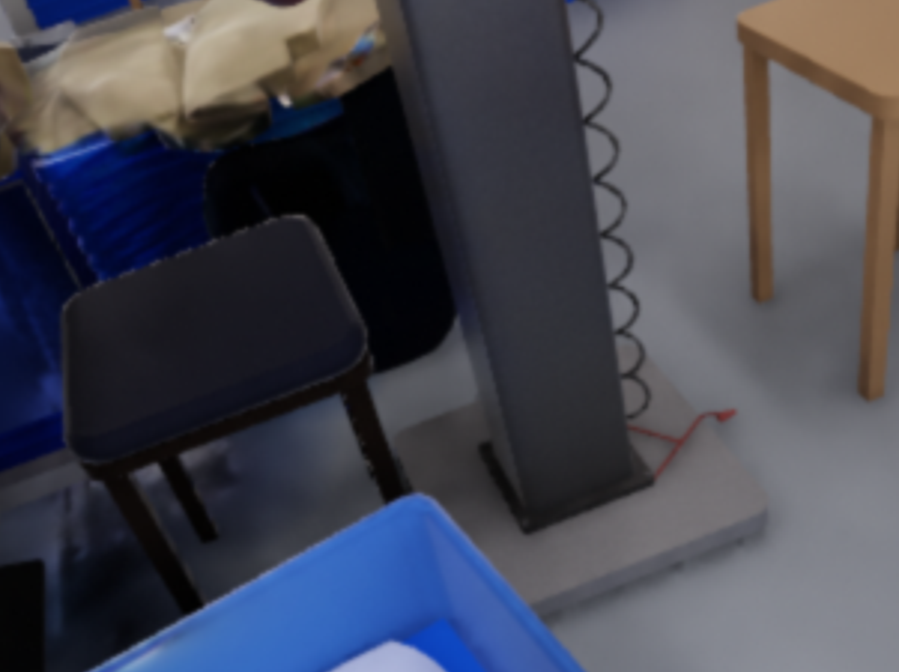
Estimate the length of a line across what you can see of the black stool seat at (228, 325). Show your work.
Actual size ≈ 34.3 cm
Edge pixels: (62, 388), (343, 283)
Size in pixels = √((343 - 62)² + (388 - 283)²) = 300 px
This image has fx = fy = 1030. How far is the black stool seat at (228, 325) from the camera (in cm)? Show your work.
Distance = focal length · actual size / size in pixels = 1030 · 34.3 / 300 = 117.8 cm
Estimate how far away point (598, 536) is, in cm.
135.9
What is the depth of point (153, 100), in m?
1.554
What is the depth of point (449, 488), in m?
1.497
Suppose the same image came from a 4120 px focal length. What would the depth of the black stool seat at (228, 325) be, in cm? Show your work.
Distance = focal length · actual size / size in pixels = 4120 · 34.3 / 300 = 471.1 cm
